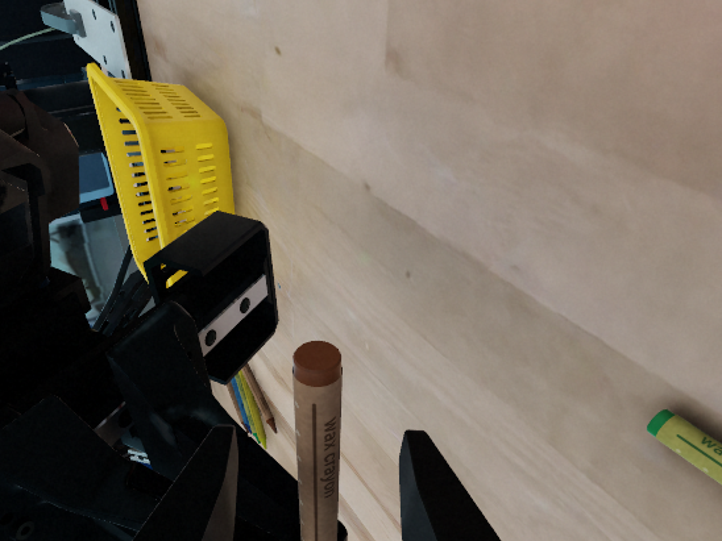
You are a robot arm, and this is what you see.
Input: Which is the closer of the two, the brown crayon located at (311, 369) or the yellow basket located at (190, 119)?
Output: brown crayon
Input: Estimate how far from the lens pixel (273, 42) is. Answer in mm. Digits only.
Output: 274
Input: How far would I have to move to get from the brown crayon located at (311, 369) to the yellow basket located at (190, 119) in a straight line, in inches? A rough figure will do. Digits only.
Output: 12
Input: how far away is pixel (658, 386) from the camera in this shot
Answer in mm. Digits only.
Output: 149
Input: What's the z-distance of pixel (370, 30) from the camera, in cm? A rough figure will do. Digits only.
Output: 21
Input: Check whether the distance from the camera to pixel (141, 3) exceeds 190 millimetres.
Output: Yes
